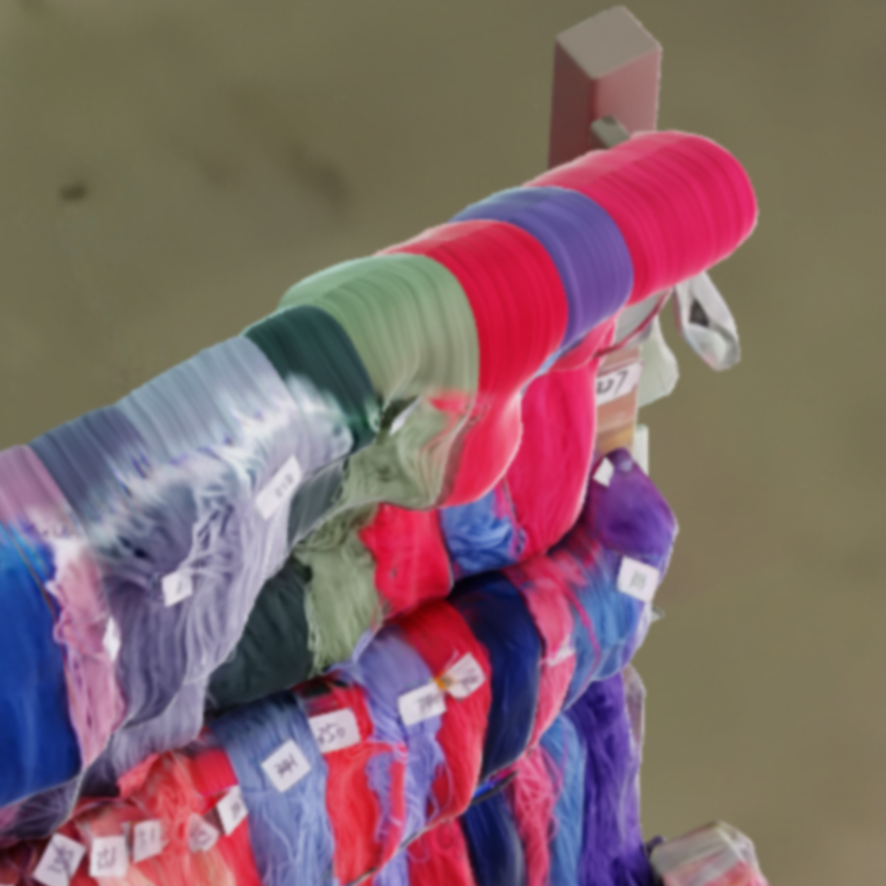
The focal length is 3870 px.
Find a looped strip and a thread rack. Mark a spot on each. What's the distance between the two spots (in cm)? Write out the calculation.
Looped strip: pixel (704, 320), depth ~ 218.5 cm
Thread rack: pixel (597, 56), depth ~ 201.1 cm
Difference in the image plane ~ 14.3 cm
Depth difference = 218.5 - 201.1 = 17.4 cm
Straight-line distance = sqrt(difference in the image plane**2 + depth difference**2) = sqrt(14.3**2 + 17.4**2) = 22.5 cm
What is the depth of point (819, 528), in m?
3.836
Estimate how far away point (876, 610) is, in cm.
378.1
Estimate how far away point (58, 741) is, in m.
1.970
